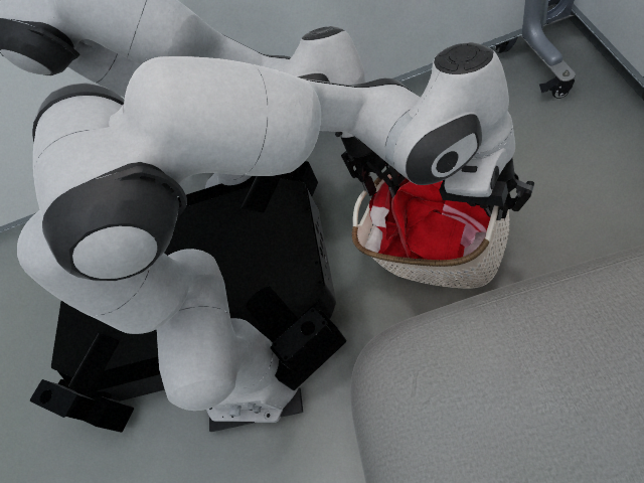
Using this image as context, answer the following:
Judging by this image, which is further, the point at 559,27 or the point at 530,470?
the point at 559,27

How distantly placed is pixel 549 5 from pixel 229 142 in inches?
47.34

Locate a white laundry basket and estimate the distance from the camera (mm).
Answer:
(485, 251), 825 mm

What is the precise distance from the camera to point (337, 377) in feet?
3.180

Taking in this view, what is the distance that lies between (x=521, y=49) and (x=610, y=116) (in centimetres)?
31.7

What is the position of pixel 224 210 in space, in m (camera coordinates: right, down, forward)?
(-0.229, -0.072, 1.102)

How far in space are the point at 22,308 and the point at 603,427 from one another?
139.3cm

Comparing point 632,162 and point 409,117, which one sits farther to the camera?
point 632,162

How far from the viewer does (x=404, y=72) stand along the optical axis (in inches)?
48.13

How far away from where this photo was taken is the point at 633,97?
110.5cm

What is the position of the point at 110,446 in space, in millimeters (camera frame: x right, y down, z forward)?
(-468, 453, 1032)

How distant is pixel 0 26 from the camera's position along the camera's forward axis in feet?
2.132

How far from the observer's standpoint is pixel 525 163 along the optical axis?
109.6 cm

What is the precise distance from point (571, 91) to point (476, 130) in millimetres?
763

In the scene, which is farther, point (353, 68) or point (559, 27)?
point (559, 27)

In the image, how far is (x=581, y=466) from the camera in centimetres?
48.5

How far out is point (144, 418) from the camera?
1043 mm

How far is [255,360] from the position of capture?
2.627 feet
